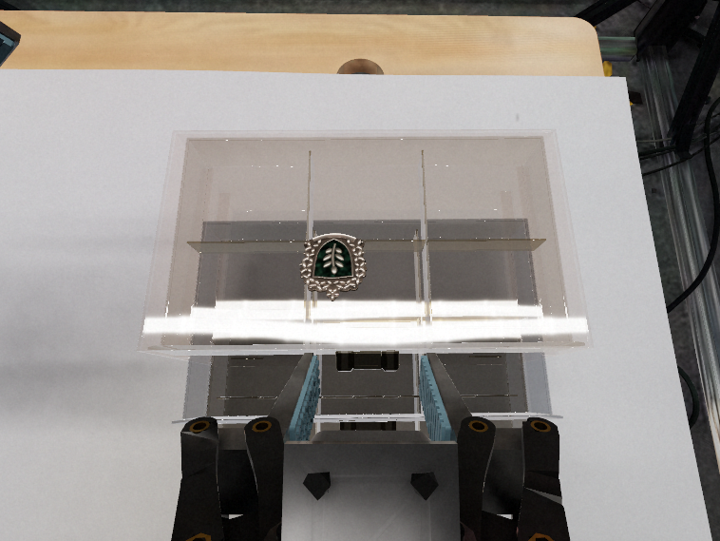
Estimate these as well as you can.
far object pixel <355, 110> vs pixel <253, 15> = Pixel <253, 15>
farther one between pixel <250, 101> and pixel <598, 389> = Pixel <250, 101>
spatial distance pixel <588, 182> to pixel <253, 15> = 380 mm
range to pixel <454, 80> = 367 mm
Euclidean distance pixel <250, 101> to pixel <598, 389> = 386 mm
